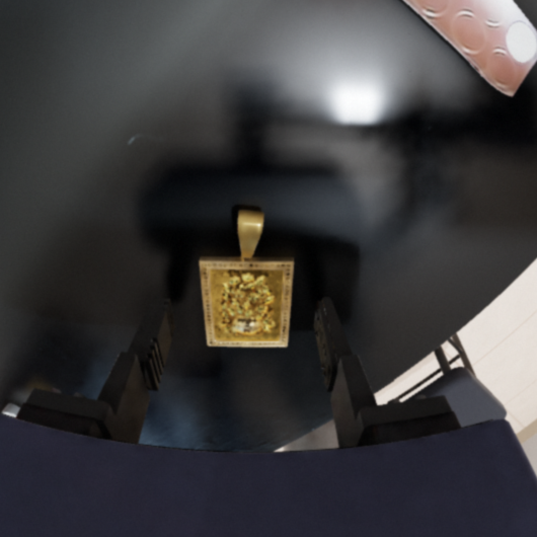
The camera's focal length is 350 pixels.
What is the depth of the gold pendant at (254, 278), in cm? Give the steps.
Actual span ≈ 3.8 cm
Endpoints: (200, 278), (292, 278)
Apparent span = 292 − 200 = 92 px
Depth = focal length × actual span ÷ apparent span = 350 × 3.8 ÷ 92 = 14.5 cm
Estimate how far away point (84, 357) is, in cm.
17.2
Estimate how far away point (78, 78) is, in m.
0.112
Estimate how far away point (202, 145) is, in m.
0.124
